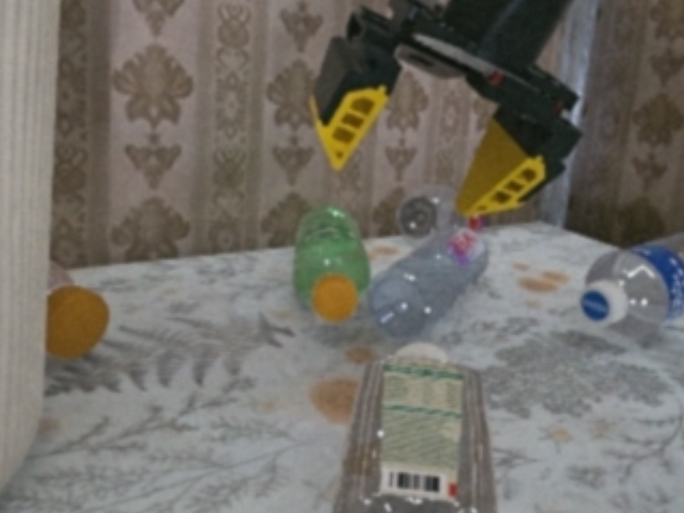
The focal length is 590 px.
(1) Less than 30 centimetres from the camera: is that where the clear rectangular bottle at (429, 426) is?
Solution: Yes
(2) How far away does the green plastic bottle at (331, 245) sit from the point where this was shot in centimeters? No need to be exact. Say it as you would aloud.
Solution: Forty-four centimetres
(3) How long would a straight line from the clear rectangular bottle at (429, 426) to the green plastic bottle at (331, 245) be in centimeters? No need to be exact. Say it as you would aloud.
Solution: Twenty-three centimetres
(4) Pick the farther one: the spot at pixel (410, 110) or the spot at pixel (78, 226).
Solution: The spot at pixel (410, 110)
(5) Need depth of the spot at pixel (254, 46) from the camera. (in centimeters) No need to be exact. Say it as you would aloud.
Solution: Fifty-six centimetres
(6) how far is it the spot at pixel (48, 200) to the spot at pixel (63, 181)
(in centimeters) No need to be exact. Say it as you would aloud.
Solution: Twenty-seven centimetres
